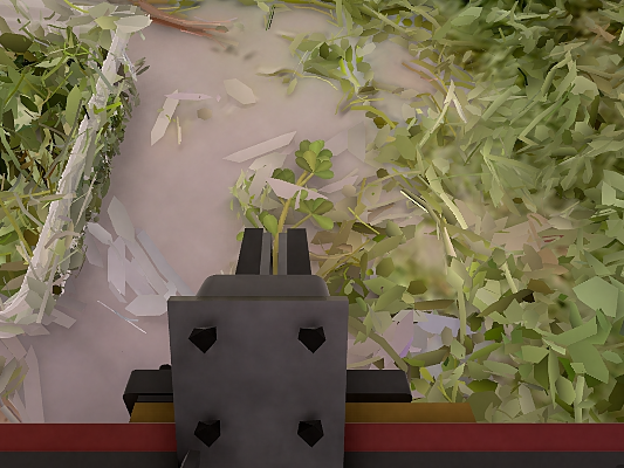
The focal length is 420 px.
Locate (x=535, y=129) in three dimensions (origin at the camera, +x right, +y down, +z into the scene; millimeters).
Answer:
(102, -48, 197)

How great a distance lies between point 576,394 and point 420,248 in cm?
7.0

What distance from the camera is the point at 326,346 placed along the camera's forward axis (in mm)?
63

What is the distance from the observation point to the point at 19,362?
0.149 meters

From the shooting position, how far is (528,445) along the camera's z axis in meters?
0.080

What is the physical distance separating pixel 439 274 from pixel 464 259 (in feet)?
0.043

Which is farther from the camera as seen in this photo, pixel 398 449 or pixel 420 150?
pixel 420 150

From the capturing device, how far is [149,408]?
0.284 ft

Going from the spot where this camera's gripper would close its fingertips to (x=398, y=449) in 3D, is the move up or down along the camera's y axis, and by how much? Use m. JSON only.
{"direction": "down", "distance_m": 0.030}

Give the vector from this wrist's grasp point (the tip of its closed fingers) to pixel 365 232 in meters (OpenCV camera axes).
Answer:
(0.036, -0.011, 0.022)

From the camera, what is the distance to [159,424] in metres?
0.080

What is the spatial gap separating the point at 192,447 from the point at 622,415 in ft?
0.510

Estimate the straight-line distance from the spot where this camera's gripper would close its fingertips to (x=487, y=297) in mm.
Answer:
84

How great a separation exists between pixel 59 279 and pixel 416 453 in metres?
0.130

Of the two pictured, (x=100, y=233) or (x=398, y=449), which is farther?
(x=100, y=233)

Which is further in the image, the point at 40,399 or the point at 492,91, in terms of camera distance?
the point at 492,91

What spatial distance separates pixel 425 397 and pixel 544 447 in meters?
0.070

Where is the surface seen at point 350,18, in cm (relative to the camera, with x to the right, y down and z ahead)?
(2.0, -11.4, 22.1)

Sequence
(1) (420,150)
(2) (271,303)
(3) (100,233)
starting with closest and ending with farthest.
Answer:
(2) (271,303) < (3) (100,233) < (1) (420,150)

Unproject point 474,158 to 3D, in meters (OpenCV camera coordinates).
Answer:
(0.073, -0.034, 0.192)

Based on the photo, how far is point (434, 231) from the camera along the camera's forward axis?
0.581ft

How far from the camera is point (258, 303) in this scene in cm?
6.1

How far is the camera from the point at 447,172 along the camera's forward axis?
0.185m

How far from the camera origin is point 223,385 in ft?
0.210

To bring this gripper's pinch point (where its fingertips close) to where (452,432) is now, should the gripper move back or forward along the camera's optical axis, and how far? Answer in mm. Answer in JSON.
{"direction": "back", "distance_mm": 73}

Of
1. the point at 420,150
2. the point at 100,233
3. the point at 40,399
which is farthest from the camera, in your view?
the point at 420,150

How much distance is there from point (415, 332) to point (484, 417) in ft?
0.116
